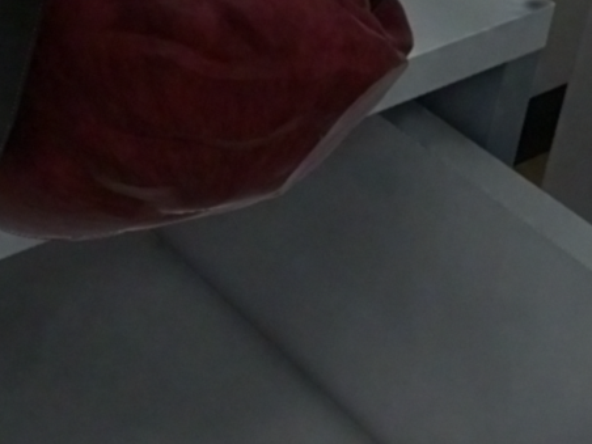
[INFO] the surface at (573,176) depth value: 651 mm.
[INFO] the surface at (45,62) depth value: 195 mm.
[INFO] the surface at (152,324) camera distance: 553 mm.
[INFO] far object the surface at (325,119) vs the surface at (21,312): The surface at (21,312).
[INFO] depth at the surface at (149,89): 193 mm.
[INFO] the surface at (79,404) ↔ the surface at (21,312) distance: 55 mm.
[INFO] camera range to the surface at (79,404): 515 mm.
